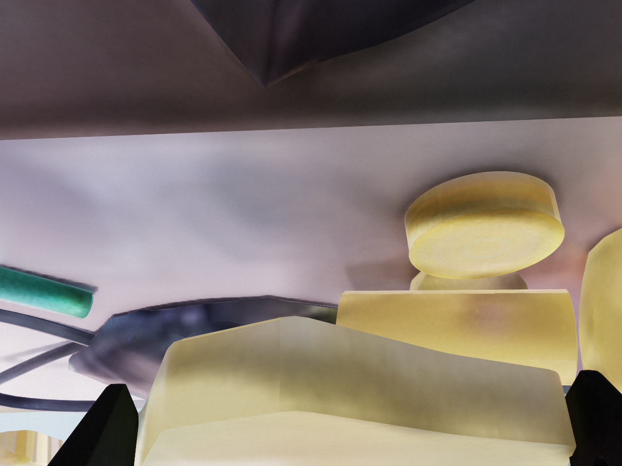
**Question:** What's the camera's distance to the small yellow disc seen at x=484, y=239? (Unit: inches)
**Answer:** 8.4 inches

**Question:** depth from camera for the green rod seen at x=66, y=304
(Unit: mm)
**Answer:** 265 millimetres

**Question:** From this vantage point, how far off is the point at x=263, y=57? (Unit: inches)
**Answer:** 4.9 inches

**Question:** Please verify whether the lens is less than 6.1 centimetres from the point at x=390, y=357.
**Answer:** No

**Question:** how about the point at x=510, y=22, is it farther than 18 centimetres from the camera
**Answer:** No

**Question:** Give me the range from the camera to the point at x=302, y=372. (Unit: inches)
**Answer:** 3.3 inches

